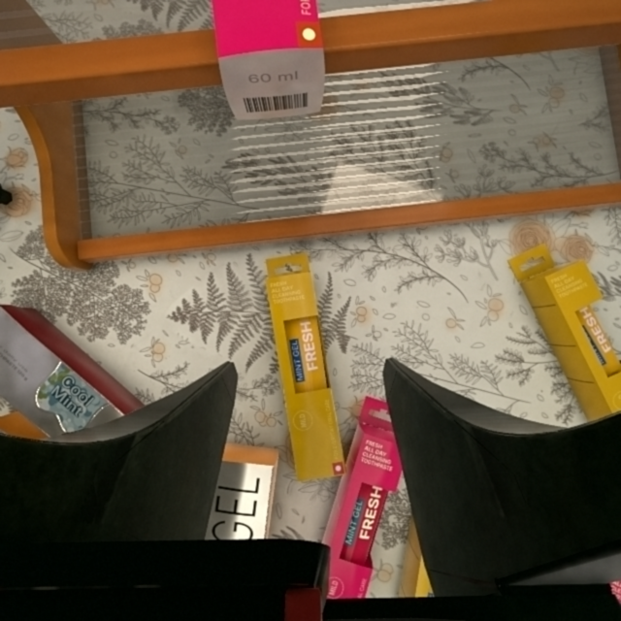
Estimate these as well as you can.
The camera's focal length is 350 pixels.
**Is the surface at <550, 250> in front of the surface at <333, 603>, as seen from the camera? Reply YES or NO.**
NO

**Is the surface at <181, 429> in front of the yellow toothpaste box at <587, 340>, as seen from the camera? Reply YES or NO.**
YES

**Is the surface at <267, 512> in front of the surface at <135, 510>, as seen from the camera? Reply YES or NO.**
NO

